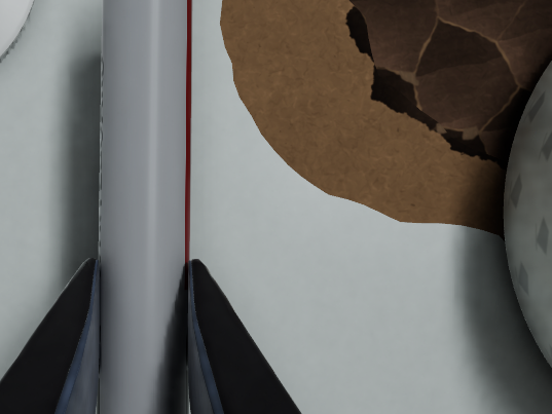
> Is point [348, 330] nearer the camera than point [183, 371], or is it the reverse? Answer in JSON.
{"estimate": "point [183, 371]"}
> the depth at point [233, 260]? Report lengths in cm. Answer in JSON.
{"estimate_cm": 16.9}
> Which is farther out, point [440, 341] or point [247, 378]? Answer in JSON.
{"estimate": "point [440, 341]"}
> Depth estimate for point [302, 199], please. Report lengths in cm. Answer in JSON.
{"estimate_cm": 17.2}
> what depth is point [438, 163] at
Report lengths in cm. Answer in JSON.
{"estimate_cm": 17.7}
